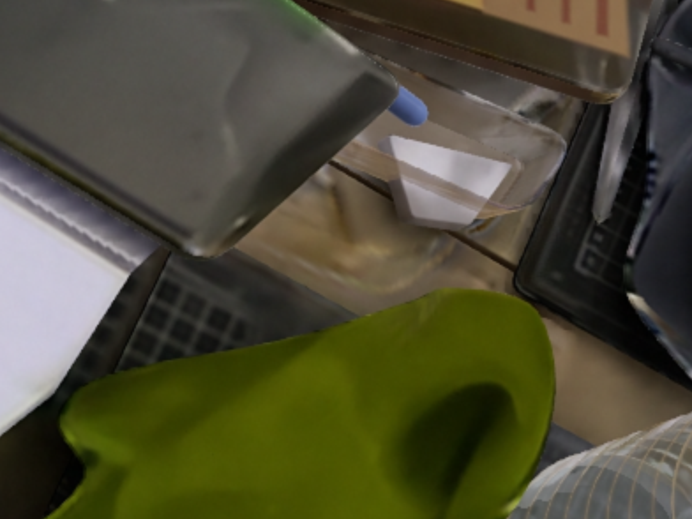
Question: More than 60 centimetres between the camera and the dark grey slab at pixel [235, 94]? Reply YES or NO.
Answer: YES

Question: Guess how far the spot at pixel [200, 408] is from the lens. (in centimetres)
Answer: 141 centimetres

Question: What depth would a depth sensor at the camera report for the spot at pixel [46, 498], in centimetres?
Answer: 142 centimetres

Question: From this vantage point, how far off is the spot at pixel [316, 168], in centimetres?
Answer: 141 centimetres

Question: Give the 3D distance separating the dark grey slab at pixel [235, 94] and the spot at pixel [97, 198]. (in centimetres)
Answer: 6 centimetres

Question: Depth reading at the spot at pixel [638, 332], in centimetres?
Answer: 151 centimetres

